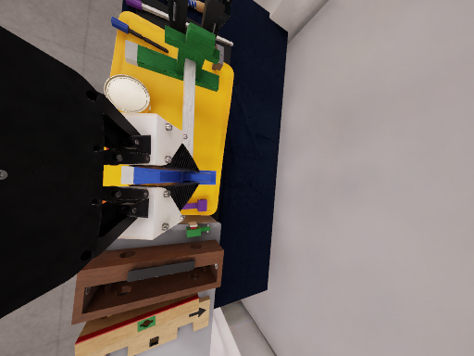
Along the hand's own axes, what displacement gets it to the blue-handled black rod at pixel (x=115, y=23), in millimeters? Left 172 millimeters, up 312 millimeters, forward 34 millimeters
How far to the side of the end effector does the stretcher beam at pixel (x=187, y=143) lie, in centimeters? Left 1.4 centimeters
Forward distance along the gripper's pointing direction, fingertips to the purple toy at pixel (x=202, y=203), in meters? 0.124 meters
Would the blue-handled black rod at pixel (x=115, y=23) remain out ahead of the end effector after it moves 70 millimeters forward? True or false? False
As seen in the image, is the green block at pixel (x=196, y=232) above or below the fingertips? Below
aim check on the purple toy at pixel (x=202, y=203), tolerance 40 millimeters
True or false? False
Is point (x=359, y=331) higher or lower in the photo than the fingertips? Lower
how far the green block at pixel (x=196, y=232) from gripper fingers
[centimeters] 17.9 centimeters
